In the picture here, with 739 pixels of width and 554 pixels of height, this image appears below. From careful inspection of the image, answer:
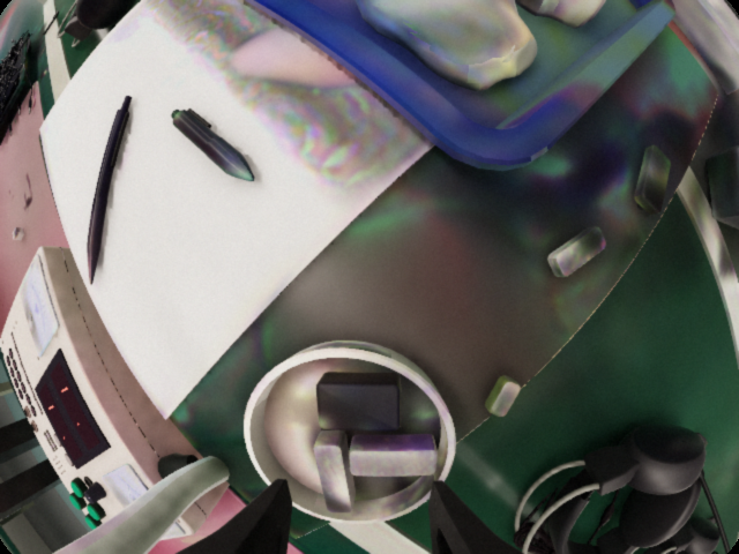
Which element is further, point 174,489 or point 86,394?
point 86,394

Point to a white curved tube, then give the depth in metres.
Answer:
(171, 494), 0.088 metres

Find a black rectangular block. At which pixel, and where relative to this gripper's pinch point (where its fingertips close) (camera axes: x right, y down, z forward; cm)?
[352, 397], offset (-0.4, -2.0, 3.6)

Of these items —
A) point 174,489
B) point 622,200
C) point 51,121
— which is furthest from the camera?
point 51,121

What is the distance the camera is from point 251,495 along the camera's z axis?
5.64 inches

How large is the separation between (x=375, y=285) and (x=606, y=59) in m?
0.162

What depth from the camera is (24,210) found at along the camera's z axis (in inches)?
8.87

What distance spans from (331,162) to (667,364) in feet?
1.053

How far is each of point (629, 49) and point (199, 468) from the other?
1.029ft

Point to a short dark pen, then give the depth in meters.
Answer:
(229, 163), 0.125 meters

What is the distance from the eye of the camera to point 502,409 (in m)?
0.123

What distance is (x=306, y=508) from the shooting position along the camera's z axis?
121 millimetres

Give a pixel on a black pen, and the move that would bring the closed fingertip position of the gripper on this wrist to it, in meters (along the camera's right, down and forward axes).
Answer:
(112,147), offset (-0.155, -0.147, 0.055)

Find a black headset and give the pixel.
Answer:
(676,449)

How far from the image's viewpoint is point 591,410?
19.0cm

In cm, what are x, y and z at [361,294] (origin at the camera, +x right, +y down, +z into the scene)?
(-0.3, 0.8, 13.6)

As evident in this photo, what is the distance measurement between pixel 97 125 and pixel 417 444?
28.3 cm

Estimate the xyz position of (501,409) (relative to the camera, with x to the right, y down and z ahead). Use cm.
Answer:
(5.9, 5.9, 12.3)

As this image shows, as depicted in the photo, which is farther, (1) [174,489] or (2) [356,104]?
(2) [356,104]

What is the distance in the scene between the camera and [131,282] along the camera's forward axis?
5.62 inches

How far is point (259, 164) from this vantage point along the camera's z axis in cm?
13.6

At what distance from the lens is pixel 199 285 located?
0.457 feet
